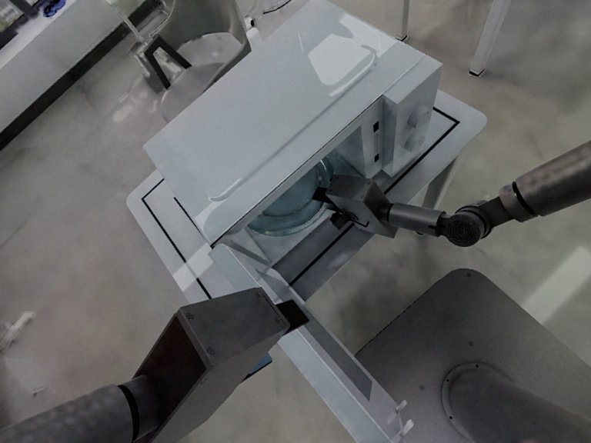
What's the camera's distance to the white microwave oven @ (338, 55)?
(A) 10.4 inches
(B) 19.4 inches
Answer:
B
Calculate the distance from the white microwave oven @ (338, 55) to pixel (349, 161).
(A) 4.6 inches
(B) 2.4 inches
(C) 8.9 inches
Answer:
C
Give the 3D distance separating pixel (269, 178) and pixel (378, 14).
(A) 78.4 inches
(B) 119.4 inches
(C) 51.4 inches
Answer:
A
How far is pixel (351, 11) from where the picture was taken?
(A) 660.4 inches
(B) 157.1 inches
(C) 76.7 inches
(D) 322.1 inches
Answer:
C
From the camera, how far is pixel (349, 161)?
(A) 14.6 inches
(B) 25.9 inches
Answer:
B
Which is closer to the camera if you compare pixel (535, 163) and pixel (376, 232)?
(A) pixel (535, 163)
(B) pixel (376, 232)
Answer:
B
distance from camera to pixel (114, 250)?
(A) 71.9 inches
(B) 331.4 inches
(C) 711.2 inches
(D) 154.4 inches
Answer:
A
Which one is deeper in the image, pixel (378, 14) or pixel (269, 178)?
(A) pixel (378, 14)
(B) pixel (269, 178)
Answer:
A
